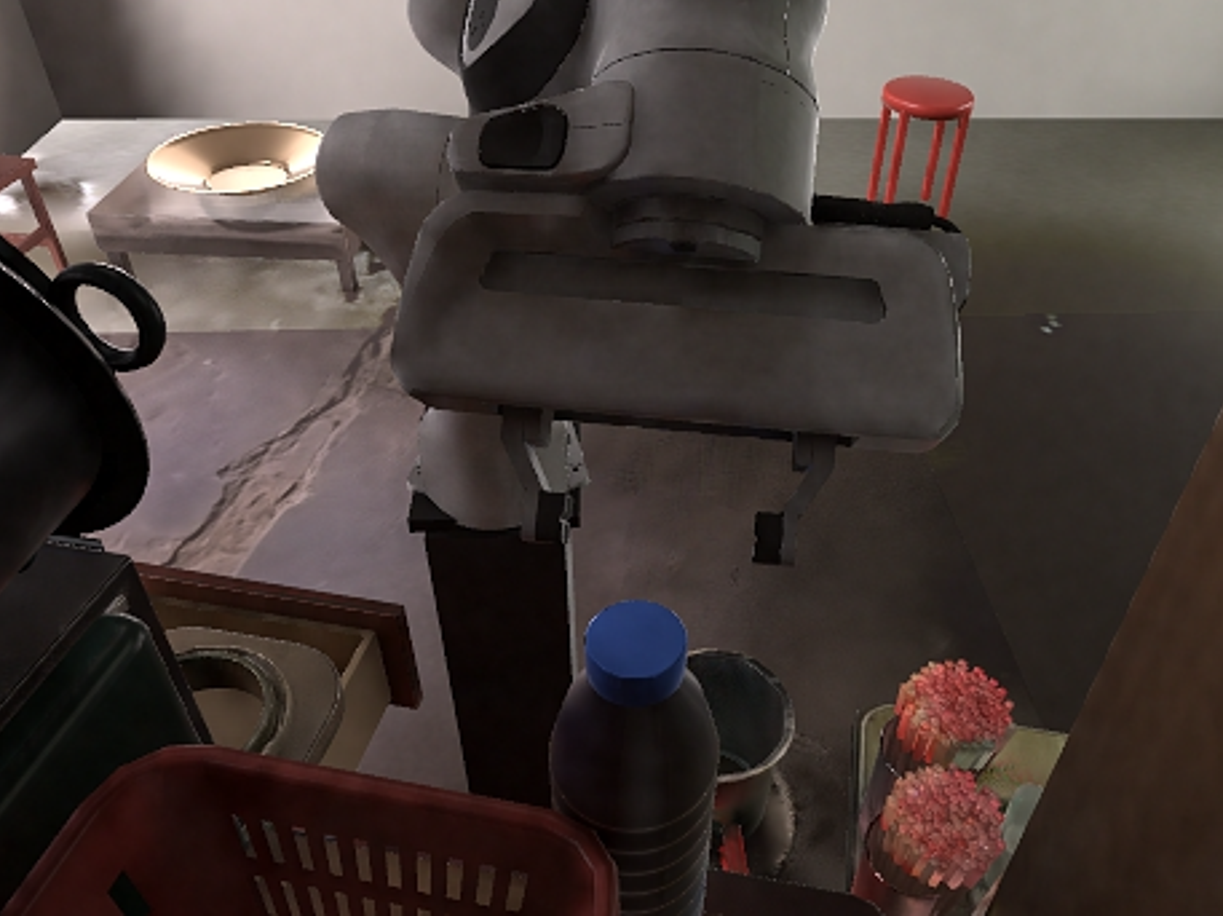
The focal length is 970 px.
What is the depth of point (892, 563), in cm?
207.9
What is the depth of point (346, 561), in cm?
203.2
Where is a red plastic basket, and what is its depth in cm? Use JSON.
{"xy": [169, 826], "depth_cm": 31.6}
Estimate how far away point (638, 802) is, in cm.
28.9
